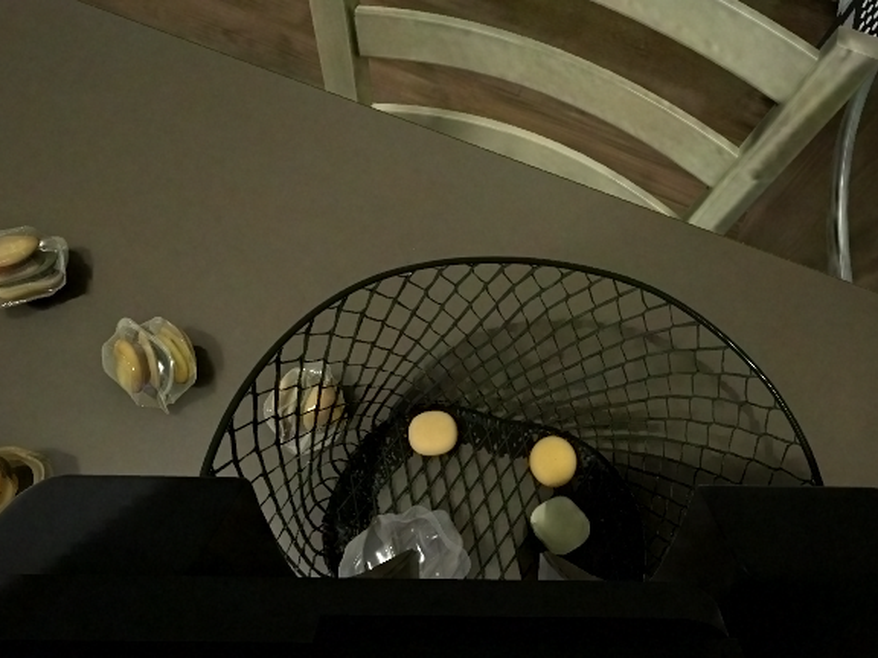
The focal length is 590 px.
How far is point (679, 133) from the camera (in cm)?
53.8
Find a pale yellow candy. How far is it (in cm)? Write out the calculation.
Location: (424, 433)
Edge pixels: (408, 433), (457, 433)
Size in pixels = 457 - 408 = 49 px
Actual size ~ 2.3 cm
Depth = focal length * actual size / size in pixels = 590 * 2.3 / 49 = 27.7 cm
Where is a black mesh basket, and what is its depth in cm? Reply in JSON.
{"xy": [340, 501], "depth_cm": 27.4}
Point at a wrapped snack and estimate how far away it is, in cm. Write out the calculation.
Location: (148, 358)
Edge pixels: (126, 389), (176, 327)
Size in pixels = sqrt((176 - 126)**2 + (389 - 327)**2) = 80 px
Actual size ~ 3.5 cm
Depth = focal length * actual size / size in pixels = 590 * 3.5 / 80 = 25.8 cm
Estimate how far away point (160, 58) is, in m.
0.376
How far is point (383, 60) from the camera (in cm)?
164.4
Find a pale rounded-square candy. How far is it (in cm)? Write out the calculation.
Location: (560, 521)
Edge pixels: (539, 504), (580, 545)
Size in pixels = sqrt((580 - 539)**2 + (545 - 504)**2) = 58 px
Actual size ~ 2.6 cm
Depth = focal length * actual size / size in pixels = 590 * 2.6 / 58 = 26.4 cm
